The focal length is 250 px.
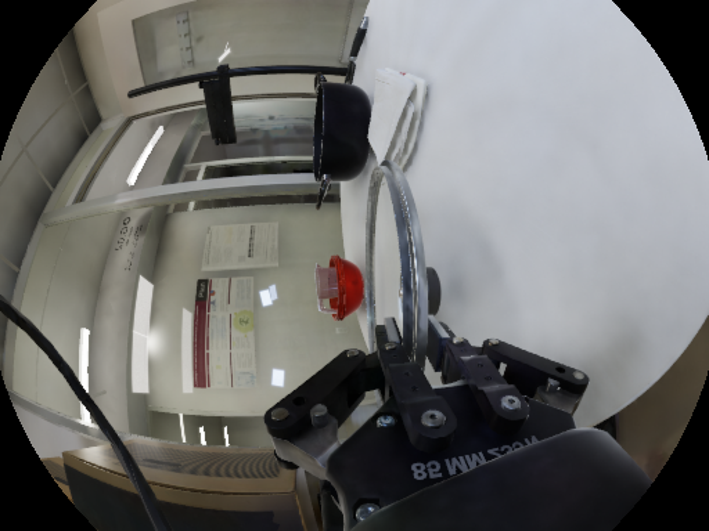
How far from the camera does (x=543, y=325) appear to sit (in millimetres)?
139

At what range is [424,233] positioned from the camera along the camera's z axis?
0.309 metres

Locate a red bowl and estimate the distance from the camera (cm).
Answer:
(356, 277), 58.1 cm

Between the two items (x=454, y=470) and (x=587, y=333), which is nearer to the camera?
(x=454, y=470)

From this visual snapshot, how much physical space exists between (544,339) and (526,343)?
18 mm

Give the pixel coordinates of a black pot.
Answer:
[333,137]

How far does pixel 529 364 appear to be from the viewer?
0.087m

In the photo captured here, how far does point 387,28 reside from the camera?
330 mm

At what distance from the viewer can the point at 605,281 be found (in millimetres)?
93

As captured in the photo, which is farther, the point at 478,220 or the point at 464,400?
the point at 478,220

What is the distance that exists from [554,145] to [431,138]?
0.172m

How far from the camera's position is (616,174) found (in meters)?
0.078

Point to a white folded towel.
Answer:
(393, 122)

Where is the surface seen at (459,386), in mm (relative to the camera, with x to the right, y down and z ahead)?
(40, 46, 84)

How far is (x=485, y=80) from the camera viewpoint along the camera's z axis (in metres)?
0.162

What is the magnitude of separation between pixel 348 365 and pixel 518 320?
142mm

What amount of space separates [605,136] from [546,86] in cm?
5.8

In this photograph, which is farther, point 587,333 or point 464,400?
point 587,333

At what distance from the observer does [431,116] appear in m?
0.259

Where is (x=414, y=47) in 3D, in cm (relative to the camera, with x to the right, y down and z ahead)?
(8.5, -30.8, 26.0)
